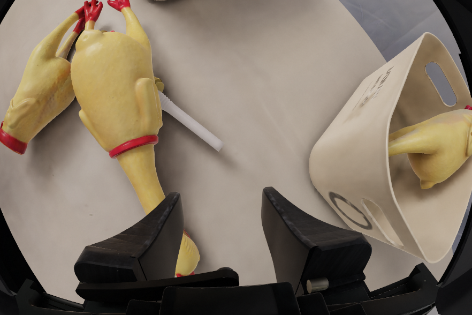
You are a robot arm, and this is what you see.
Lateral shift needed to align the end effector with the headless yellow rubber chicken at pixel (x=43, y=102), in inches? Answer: 7.9 inches left.
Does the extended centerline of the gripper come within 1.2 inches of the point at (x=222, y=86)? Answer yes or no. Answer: No.
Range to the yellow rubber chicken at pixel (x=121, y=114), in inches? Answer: Approx. 6.6 inches.
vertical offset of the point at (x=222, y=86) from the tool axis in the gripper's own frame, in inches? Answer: 2.2 inches up.
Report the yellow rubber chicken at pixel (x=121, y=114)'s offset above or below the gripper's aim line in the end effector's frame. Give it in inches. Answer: 1.7 inches up.
